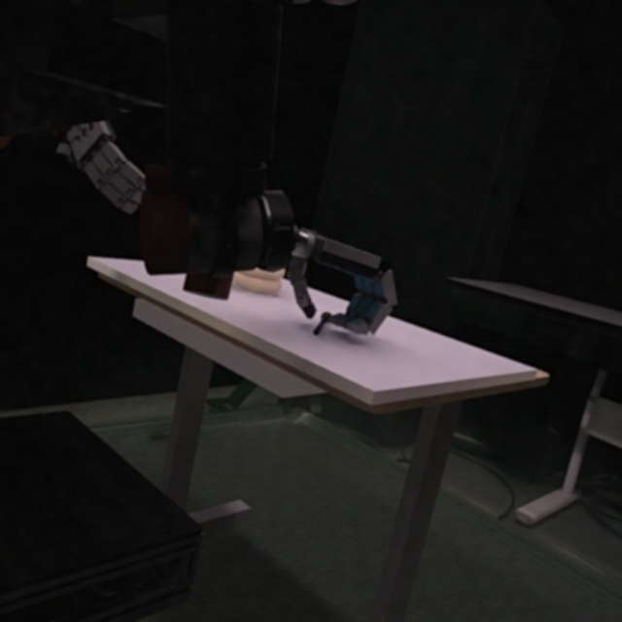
### Need the camera-distance difference: pixel (123, 525) minus pixel (165, 3).
320 mm.

### distance camera pixel (264, 141)
607 mm.

### Find the distance between pixel (10, 473) and pixel (264, 141).
795 mm.

### What depth would a depth sensor at the camera report for pixel (10, 473)?
1068 mm.

### Could you work out the distance between pixel (165, 3) and pixel (106, 128)?
841 mm.

